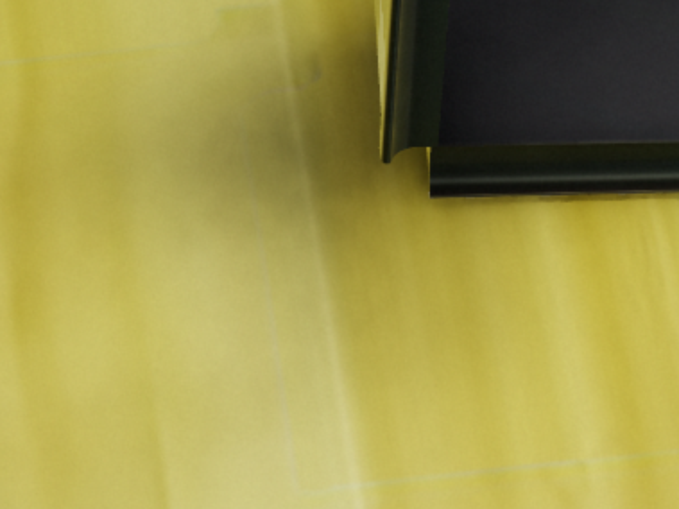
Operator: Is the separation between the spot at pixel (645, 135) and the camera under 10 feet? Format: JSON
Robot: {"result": true}
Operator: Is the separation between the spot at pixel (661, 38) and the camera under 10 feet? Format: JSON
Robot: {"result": true}
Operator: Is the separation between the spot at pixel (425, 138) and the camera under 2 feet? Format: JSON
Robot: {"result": false}
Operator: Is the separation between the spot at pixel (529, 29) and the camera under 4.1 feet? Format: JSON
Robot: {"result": false}
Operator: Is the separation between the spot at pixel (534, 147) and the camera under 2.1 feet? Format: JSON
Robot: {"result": false}
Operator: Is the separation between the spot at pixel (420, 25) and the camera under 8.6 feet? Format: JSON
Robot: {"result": true}
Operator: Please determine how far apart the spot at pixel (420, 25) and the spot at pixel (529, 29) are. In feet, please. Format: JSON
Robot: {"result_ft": 0.4}
